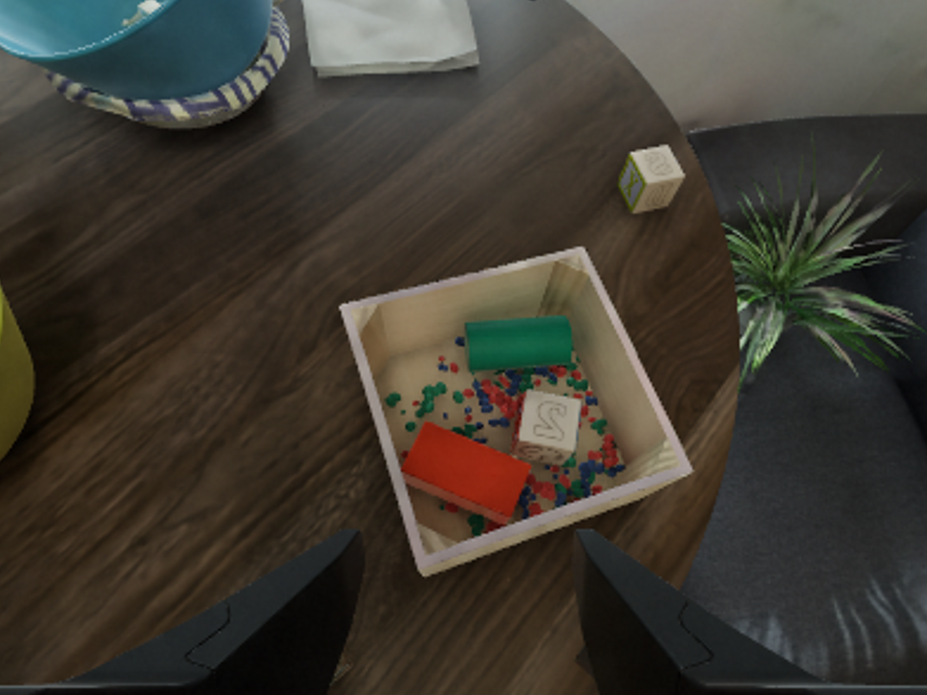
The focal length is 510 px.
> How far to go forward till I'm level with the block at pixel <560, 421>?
Around 153 mm
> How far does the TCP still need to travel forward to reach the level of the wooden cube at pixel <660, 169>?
Around 276 mm
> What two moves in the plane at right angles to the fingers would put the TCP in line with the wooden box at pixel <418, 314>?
Left: 34 mm / up: 33 mm
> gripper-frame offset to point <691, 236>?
Right: 147 mm / up: 76 mm / forward: 285 mm
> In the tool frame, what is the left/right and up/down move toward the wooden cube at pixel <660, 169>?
Right: 118 mm / up: 118 mm
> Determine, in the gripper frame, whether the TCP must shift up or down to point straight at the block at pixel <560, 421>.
Down
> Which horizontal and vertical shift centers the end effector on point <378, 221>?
Left: 72 mm / up: 84 mm
